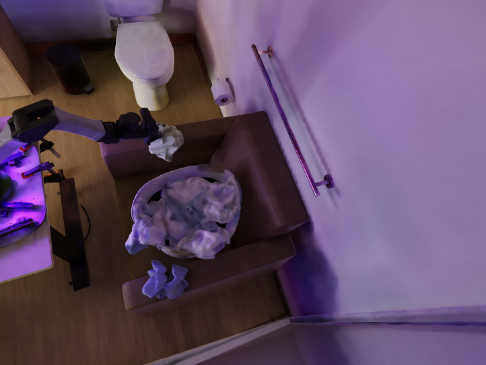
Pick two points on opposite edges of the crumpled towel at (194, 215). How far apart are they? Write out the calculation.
Physical size ≈ 37.8 cm
Edge pixels: (133, 211), (232, 218)
Size in the image = √((232 − 133)² + (218 − 211)²) = 99 px
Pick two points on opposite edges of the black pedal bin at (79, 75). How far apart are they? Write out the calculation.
Physical size ≈ 21.4 cm
Edge pixels: (56, 78), (84, 62)
Size in the image = √((84 − 56)² + (78 − 62)²) = 32 px
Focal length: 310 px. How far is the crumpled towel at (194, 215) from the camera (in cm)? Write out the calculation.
Depth = focal length × physical size ÷ size in the image = 310 × 37.8 ÷ 99 = 118.4 cm
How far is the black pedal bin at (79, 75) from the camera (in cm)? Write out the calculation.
Depth = focal length × physical size ÷ size in the image = 310 × 21.4 ÷ 32 = 207.3 cm
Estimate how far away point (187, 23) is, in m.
2.531
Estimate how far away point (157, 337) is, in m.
1.683
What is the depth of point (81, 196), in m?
1.933
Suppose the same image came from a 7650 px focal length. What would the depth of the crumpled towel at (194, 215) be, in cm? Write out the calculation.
Depth = focal length × physical size ÷ size in the image = 7650 × 37.8 ÷ 99 = 2920.9 cm
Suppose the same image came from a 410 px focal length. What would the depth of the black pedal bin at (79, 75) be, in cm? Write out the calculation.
Depth = focal length × physical size ÷ size in the image = 410 × 21.4 ÷ 32 = 274.2 cm
